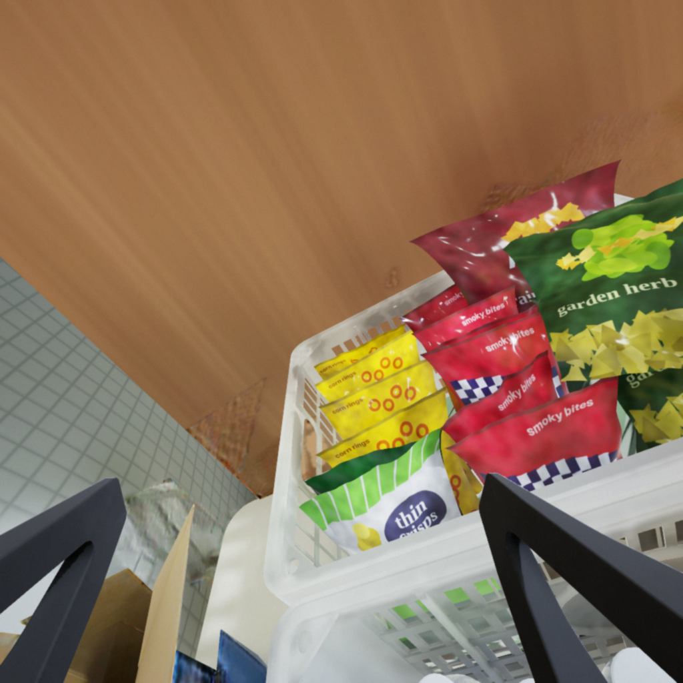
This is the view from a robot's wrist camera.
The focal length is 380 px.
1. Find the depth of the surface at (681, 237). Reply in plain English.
About 22.7 cm.
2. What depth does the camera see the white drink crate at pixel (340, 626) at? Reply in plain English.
It's 22.7 cm away.
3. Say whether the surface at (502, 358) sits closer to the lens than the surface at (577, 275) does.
no
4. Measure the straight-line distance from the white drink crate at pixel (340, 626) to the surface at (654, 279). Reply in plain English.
Roughly 28.1 cm in a straight line.
